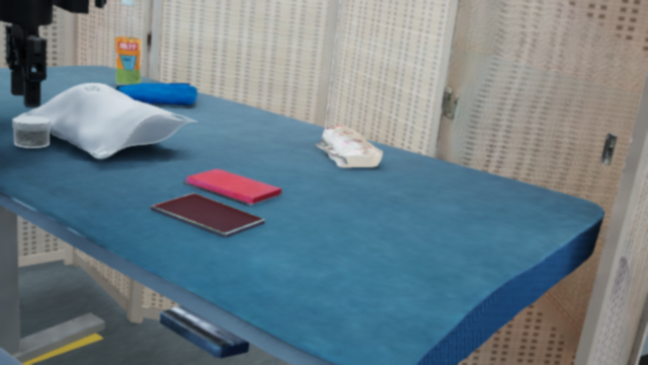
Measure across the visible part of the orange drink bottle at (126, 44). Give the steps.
Real size ≈ 5.9 cm
Endpoints: (115, 44), (141, 44)
Apparent size = 141 - 115 = 26 px
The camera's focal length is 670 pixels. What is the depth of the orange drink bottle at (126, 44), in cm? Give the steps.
Distance from the camera = focal length * real size / apparent size = 670 * 5.9 / 26 = 152.0 cm
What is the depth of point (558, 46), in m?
1.224
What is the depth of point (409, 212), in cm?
94.0
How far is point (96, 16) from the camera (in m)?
1.939
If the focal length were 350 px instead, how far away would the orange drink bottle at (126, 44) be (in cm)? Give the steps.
Distance from the camera = focal length * real size / apparent size = 350 * 5.9 / 26 = 79.4 cm
